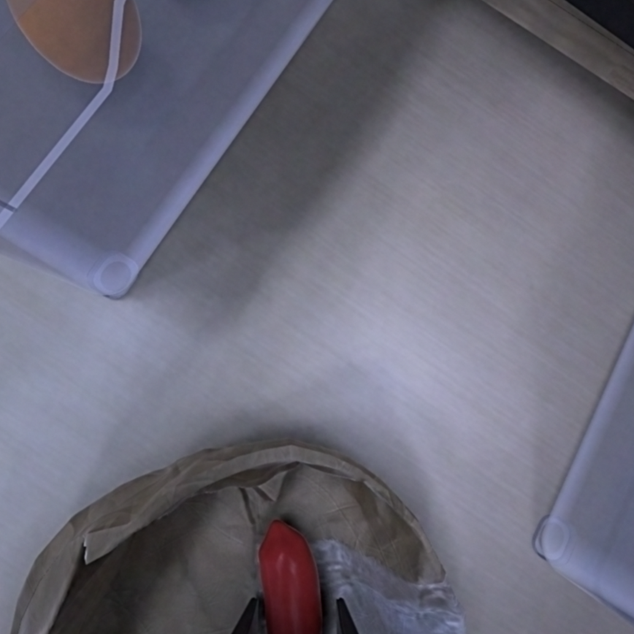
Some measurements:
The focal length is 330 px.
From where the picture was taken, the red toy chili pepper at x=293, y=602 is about 11.0 cm away.
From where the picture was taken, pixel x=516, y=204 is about 17.7 cm away.
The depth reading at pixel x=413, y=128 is 17.8 cm.
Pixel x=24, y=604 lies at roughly 9.1 cm from the camera.
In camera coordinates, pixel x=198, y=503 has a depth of 13.0 cm.
